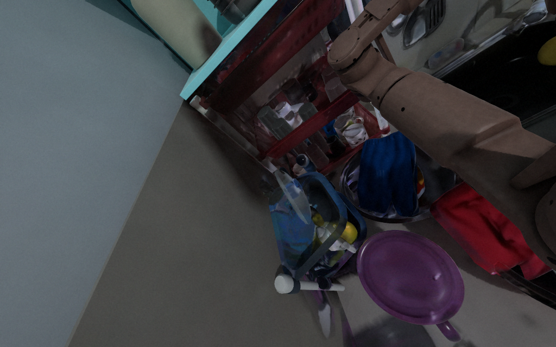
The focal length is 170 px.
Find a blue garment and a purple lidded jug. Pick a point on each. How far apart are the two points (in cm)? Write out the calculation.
Blue garment: pixel (378, 175), depth ~ 50.9 cm
Purple lidded jug: pixel (411, 265), depth ~ 32.2 cm
Gap across the image ~ 18.0 cm
Depth gap = 50.9 - 32.2 = 18.7 cm
Distance = sqrt(gap across the image**2 + depth gap**2) = sqrt(18.0**2 + 18.7**2) = 26.0 cm
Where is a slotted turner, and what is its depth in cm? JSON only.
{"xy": [430, 3], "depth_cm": 58.5}
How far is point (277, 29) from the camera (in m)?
0.339
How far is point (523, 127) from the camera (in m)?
0.466
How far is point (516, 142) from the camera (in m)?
0.165
